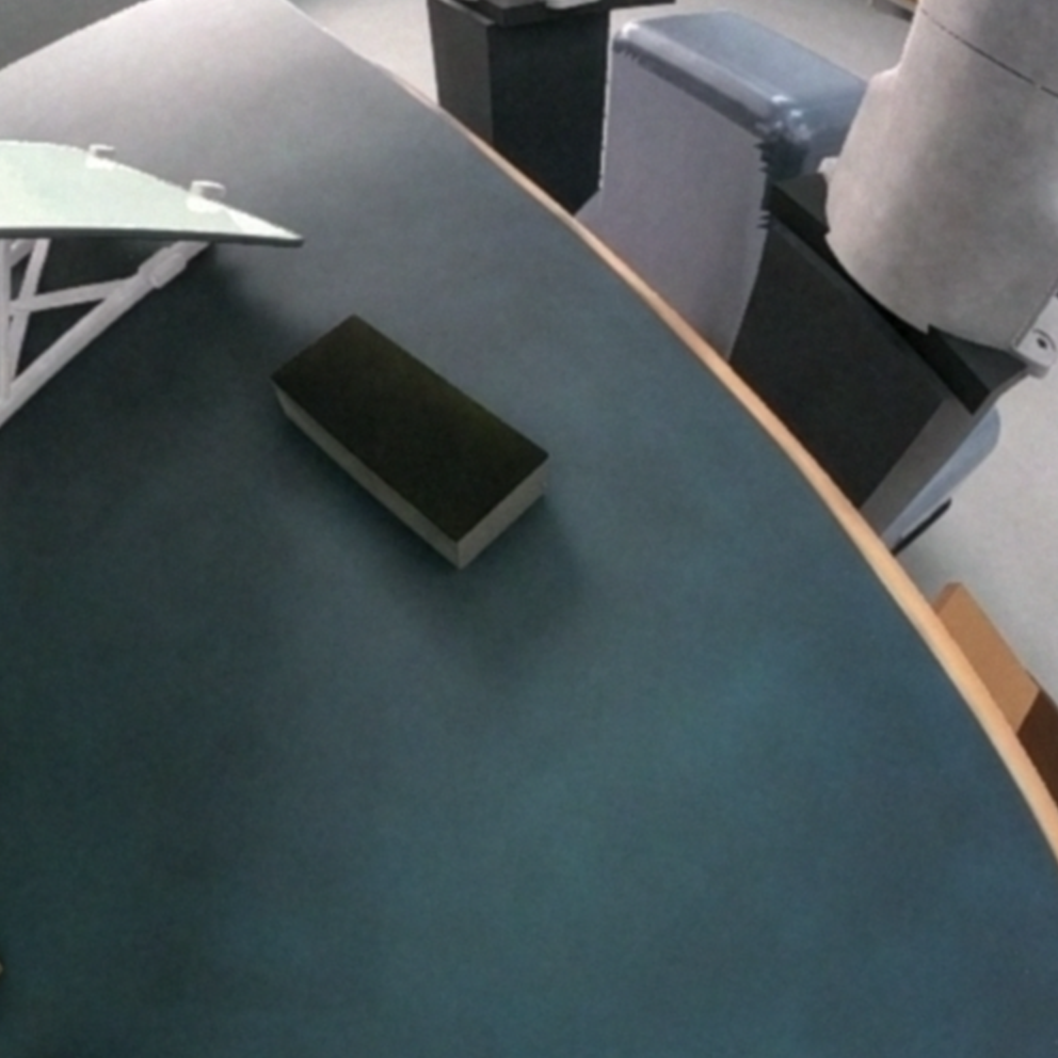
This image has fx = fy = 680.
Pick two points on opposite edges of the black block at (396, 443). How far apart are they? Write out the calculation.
Real size ≈ 5.2 cm
Edges: (362, 484), (449, 383)
Size in the image = √((449 - 362)² + (484 - 383)²) = 133 px
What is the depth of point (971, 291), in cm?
24.3
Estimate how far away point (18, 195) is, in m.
0.23
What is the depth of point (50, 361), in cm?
31.7
